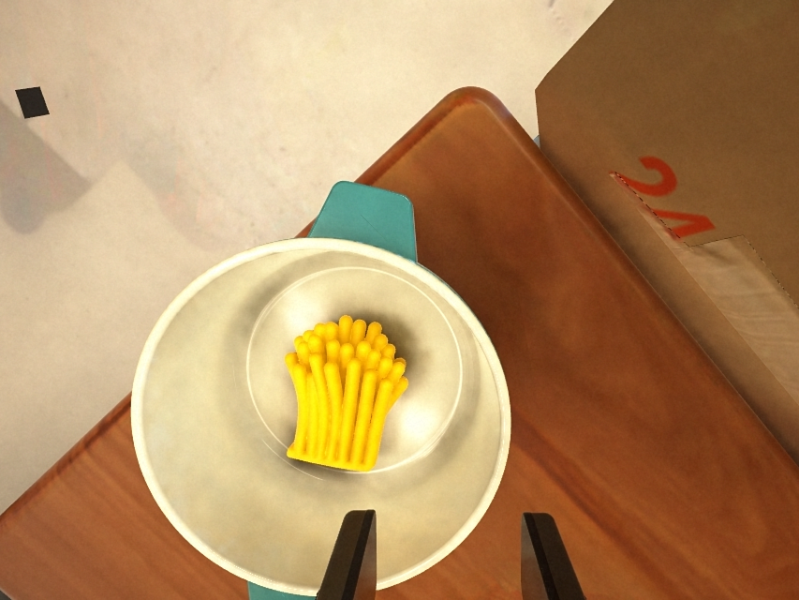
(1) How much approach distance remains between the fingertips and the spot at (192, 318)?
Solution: 5.2 cm
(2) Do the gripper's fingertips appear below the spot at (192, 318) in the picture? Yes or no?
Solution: yes
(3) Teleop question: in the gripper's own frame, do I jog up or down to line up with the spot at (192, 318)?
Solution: up
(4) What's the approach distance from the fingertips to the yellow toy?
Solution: 7.8 cm
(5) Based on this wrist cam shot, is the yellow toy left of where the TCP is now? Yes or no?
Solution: yes
